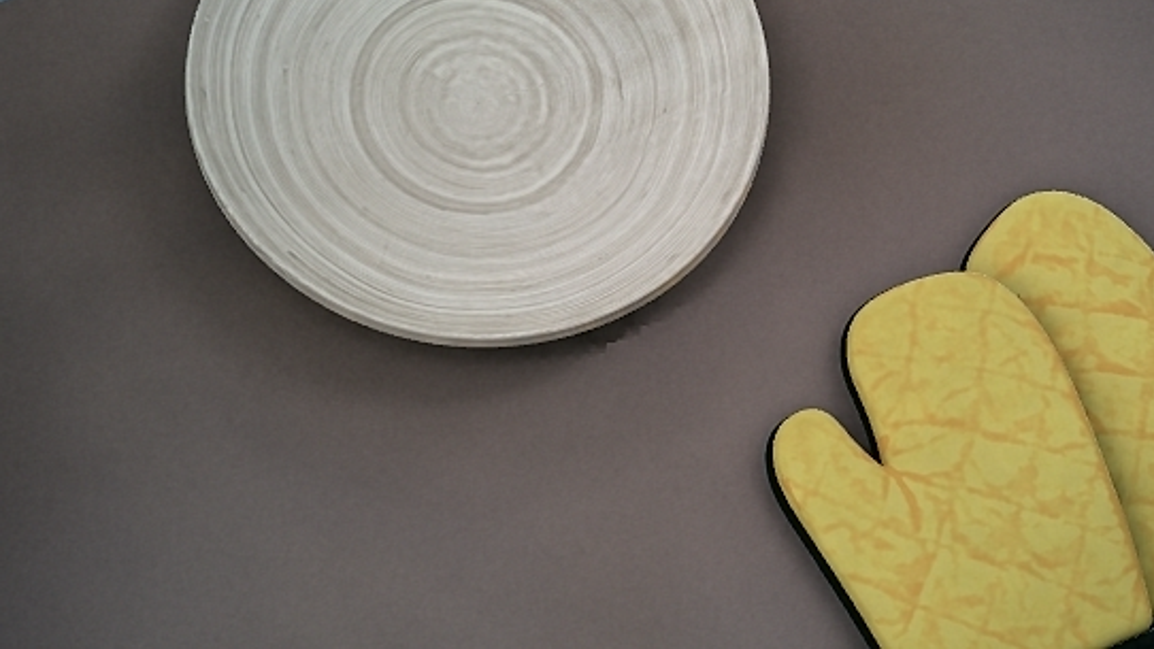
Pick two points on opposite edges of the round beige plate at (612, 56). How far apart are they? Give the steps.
Real span ~ 29.6 cm
Edges: (185, 87), (768, 87)
Apparent span = 768 - 185 = 583 px
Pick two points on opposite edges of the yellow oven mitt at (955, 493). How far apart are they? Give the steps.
Real span ~ 15.1 cm
Edges: (807, 550), (1096, 441)
Apparent span = sqrt((1096 - 807)**2 + (550 - 441)**2) = 309 px
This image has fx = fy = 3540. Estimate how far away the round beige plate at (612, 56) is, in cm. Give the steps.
Depth = focal length * real span / apparent span = 3540 * 29.6 / 583 = 179.7 cm
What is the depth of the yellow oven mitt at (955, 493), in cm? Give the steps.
Depth = focal length * real span / apparent span = 3540 * 15.1 / 309 = 173.0 cm
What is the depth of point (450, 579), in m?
1.721
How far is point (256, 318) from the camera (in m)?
1.778
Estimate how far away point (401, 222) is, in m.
1.787
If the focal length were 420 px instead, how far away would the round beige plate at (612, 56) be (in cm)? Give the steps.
Depth = focal length * real span / apparent span = 420 * 29.6 / 583 = 21.3 cm
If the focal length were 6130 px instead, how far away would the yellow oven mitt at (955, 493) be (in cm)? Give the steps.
Depth = focal length * real span / apparent span = 6130 * 15.1 / 309 = 299.6 cm
